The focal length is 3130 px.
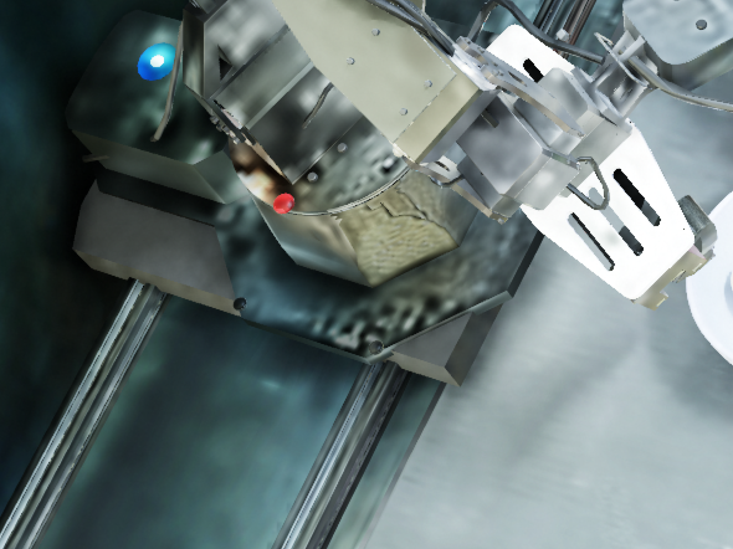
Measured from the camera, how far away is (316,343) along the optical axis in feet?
5.546

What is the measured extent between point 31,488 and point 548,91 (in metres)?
0.471

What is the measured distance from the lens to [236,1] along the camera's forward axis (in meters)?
1.584

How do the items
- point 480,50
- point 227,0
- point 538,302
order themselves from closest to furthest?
point 480,50 → point 227,0 → point 538,302

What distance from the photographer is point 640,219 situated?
56.49 inches

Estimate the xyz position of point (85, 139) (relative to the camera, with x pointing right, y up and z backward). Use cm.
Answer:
(-16.0, 7.7, -177.5)

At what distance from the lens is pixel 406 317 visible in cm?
167.2

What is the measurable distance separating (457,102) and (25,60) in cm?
44.3

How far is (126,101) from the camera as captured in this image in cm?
176.3

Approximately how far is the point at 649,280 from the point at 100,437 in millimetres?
448

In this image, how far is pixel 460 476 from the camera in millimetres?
1658

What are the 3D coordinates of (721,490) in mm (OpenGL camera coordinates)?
(181, -110, -1594)

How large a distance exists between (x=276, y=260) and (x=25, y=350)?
0.490ft

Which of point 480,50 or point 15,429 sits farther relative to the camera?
point 15,429

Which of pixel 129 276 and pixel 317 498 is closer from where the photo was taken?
pixel 317 498

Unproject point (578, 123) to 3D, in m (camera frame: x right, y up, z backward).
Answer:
(0.096, 0.068, -1.412)

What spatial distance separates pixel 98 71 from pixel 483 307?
28.0cm

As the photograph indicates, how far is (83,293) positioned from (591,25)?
1.079 ft

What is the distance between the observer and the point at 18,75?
5.644 feet

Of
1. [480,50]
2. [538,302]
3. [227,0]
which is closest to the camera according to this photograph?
[480,50]

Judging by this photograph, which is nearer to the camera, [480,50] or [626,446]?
[480,50]

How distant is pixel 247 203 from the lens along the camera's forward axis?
175.2 cm

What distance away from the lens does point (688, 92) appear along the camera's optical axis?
1411 millimetres
